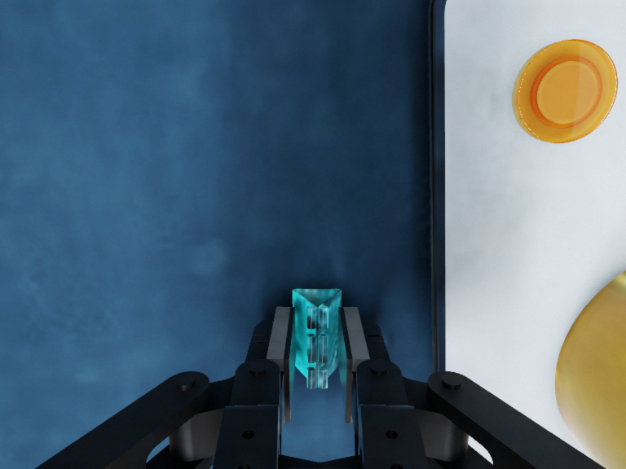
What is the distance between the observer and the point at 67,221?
0.527 ft

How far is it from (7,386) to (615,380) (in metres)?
0.218

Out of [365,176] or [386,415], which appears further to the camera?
[365,176]

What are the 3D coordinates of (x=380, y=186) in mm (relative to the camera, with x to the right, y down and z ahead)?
(23, -16, 157)

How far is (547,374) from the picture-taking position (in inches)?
6.78

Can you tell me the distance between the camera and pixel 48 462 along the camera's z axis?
0.305ft

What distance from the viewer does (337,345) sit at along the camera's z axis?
0.169 metres

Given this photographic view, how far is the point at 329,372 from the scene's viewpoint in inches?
6.54

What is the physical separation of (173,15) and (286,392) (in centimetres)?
12.0

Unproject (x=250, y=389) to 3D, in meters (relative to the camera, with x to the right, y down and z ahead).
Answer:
(-0.016, 0.039, 0.116)

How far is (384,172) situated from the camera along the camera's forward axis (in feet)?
0.510

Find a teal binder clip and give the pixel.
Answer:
[306, 303]

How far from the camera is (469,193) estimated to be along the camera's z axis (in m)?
0.152

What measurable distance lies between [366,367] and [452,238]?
5.7cm

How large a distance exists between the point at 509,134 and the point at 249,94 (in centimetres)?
8.5

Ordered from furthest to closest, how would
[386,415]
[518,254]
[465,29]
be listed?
1. [518,254]
2. [465,29]
3. [386,415]

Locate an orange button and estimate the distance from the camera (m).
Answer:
(562, 74), 0.135 m

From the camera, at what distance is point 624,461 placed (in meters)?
0.133

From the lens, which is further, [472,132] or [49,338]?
[49,338]
